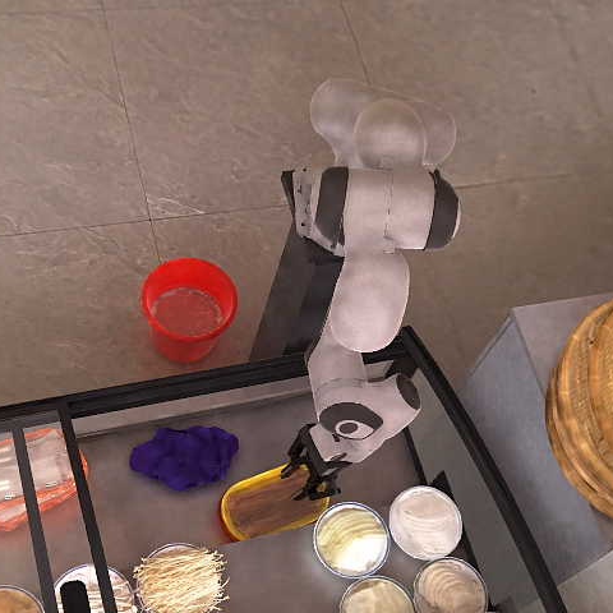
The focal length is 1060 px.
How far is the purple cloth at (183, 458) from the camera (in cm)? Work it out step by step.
Physical size: about 19.4 cm
Edges: (129, 462), (233, 455)
Apparent size = sqrt((233 - 129)^2 + (462 - 455)^2) = 104 px
Depth = focal length * physical size / apparent size = 1060 * 19.4 / 104 = 197.7 cm
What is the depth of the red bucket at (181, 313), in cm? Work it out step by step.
Physical size: about 27.1 cm
Edges: (154, 346), (215, 265)
Apparent size = sqrt((215 - 154)^2 + (346 - 265)^2) = 101 px
Depth = focal length * physical size / apparent size = 1060 * 27.1 / 101 = 284.4 cm
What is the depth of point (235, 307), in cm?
272.7
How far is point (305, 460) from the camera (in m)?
1.935
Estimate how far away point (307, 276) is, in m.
2.141
